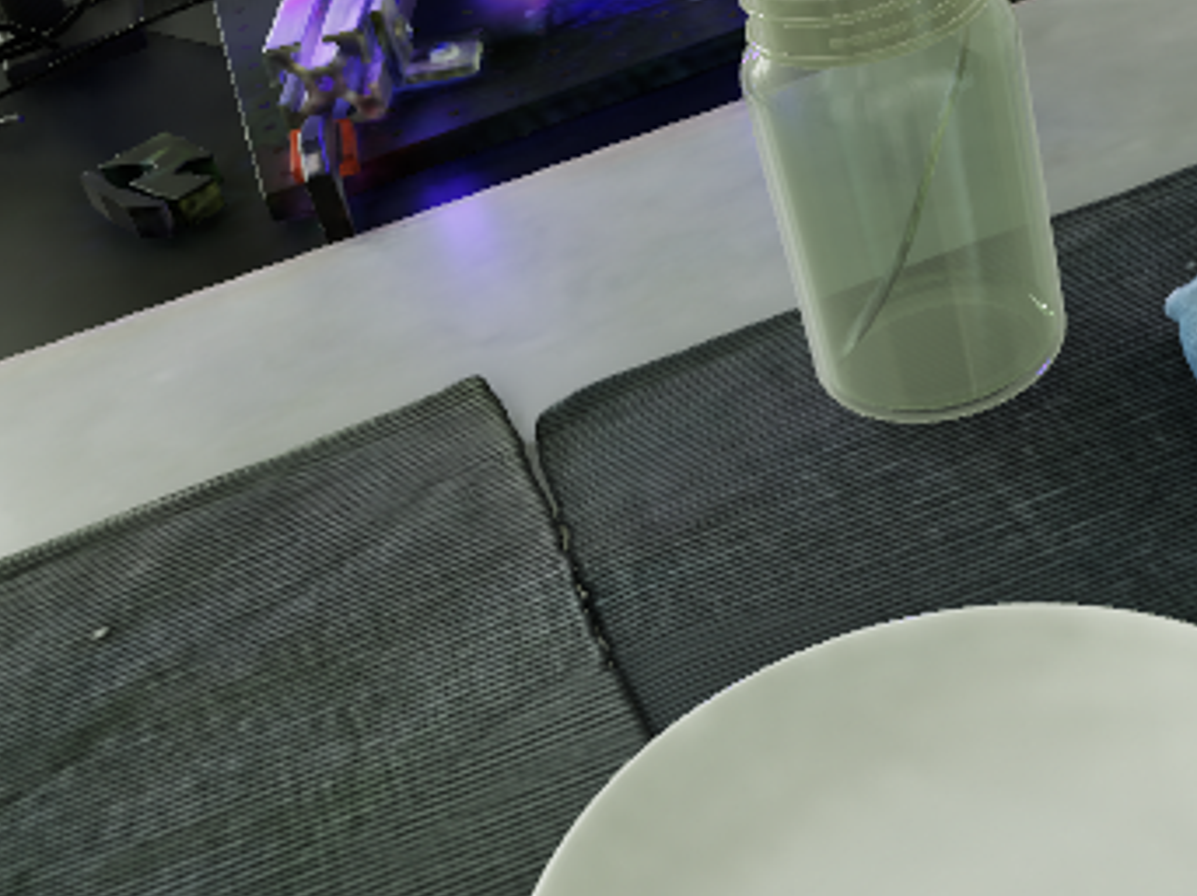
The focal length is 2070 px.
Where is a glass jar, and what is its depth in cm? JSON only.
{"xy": [904, 57], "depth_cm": 53.4}
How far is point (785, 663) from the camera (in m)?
0.50
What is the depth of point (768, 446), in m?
0.61
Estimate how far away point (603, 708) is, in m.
0.54
